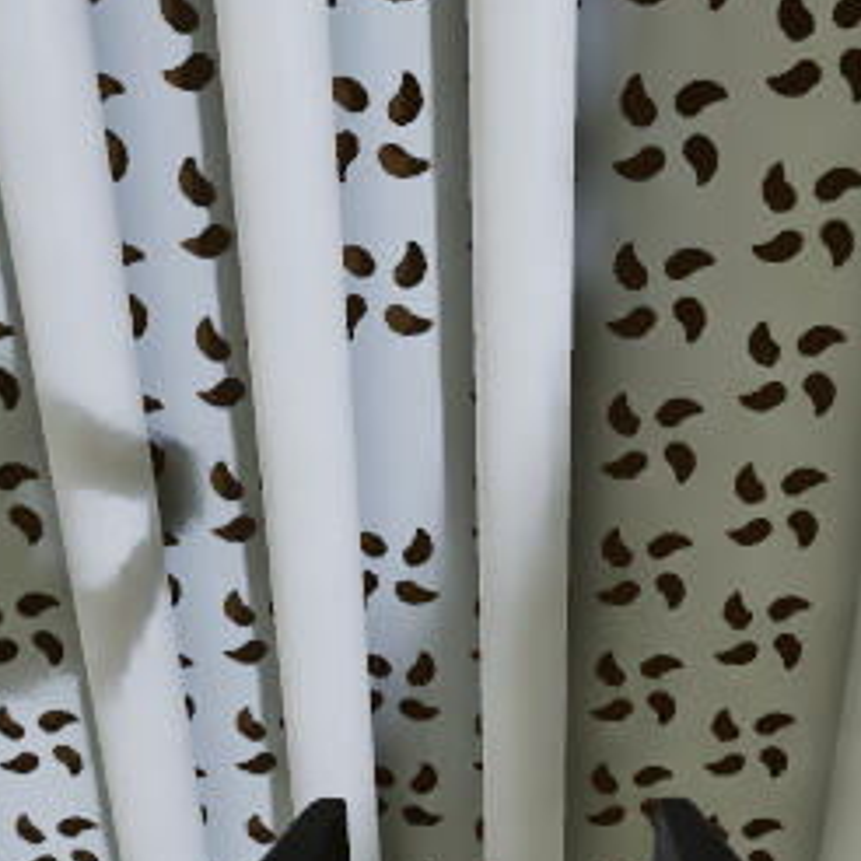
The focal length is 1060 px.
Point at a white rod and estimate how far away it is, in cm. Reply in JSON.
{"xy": [523, 166], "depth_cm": 16.9}
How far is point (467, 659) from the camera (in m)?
0.223
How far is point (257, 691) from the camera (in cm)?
22.5
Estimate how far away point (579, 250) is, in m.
0.191
